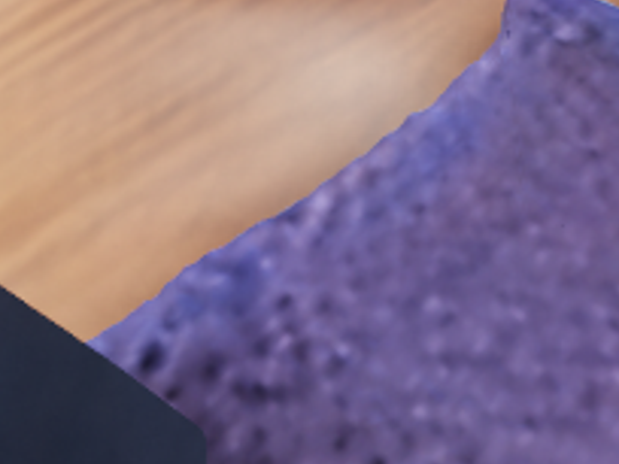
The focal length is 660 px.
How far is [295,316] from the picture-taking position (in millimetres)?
90

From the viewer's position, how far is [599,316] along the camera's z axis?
0.246ft

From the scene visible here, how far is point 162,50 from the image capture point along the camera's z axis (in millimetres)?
124

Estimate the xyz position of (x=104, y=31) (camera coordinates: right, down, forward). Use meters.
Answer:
(-0.032, -0.036, 0.129)

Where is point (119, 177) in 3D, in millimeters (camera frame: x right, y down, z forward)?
(-26, -9, 117)

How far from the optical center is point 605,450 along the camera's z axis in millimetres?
72

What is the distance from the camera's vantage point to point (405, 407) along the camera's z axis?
82 mm

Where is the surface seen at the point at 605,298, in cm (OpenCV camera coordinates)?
(3.6, 0.9, 7.5)

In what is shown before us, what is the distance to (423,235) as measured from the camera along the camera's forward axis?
0.282 feet

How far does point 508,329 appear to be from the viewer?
7.9cm

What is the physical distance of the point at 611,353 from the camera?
0.074m

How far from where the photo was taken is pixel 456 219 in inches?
3.33

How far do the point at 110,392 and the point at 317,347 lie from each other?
35mm
